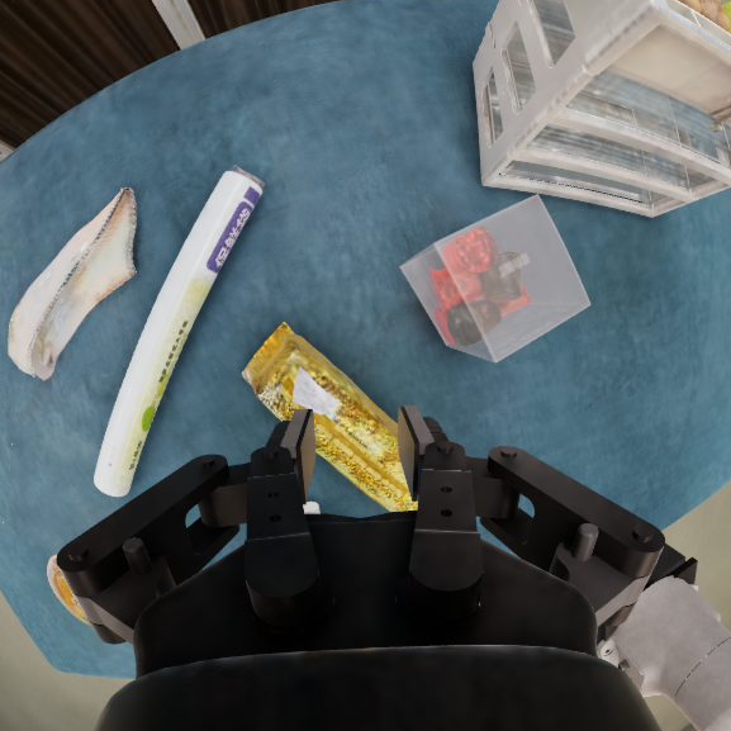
I need to know: is the point at column 299, row 470 nearer the camera than the clear box at column 484, row 297 is? Answer yes or no.
yes
What's the depth to the point at column 648, row 670?
The point at column 648, row 670 sits 28.2 centimetres from the camera.
How far is the point at column 88, row 203 from where the picture was taken?
Relative to the camera, the point at column 88, row 203 sits at a depth of 30.9 centimetres.
Distance from camera to the point at column 494, row 560: does it exceed 3.5 centimetres? Answer yes or no.
yes
In terms of distance to the camera, which is greater: the point at column 176, row 394 or the point at column 549, row 497?
Of the point at column 176, row 394 and the point at column 549, row 497, the more remote from the camera is the point at column 176, row 394.
What's the camera depth reading for the point at column 91, row 183?
Relative to the camera, the point at column 91, row 183 sits at a depth of 30.8 centimetres.
How far are the clear box at column 484, row 297 and the point at column 88, row 203 from each other?
distance from the clear box at column 484, row 297 to the point at column 88, row 203 is roughly 38.8 centimetres
